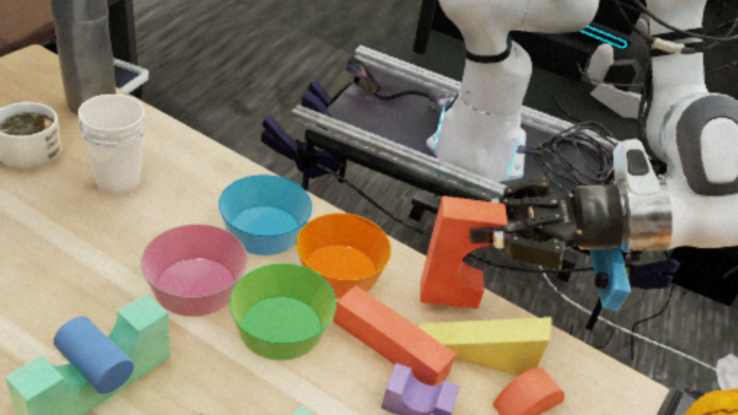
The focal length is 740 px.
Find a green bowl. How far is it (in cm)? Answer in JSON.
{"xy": [274, 293], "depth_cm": 90.3}
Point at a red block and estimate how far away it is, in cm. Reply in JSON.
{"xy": [444, 289], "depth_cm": 91.7}
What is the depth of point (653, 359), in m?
2.239
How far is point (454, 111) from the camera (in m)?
1.292
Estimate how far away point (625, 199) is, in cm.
83.8
